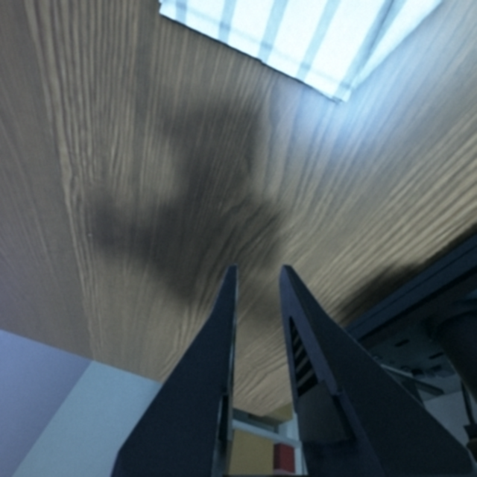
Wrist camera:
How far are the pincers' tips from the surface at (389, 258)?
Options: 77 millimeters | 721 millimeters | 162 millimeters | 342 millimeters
162 millimeters

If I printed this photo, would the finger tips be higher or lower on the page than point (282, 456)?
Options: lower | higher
higher

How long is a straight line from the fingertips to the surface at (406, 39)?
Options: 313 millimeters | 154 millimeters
154 millimeters

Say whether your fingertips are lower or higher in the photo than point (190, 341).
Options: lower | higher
higher

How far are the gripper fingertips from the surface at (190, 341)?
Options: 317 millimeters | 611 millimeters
317 millimeters

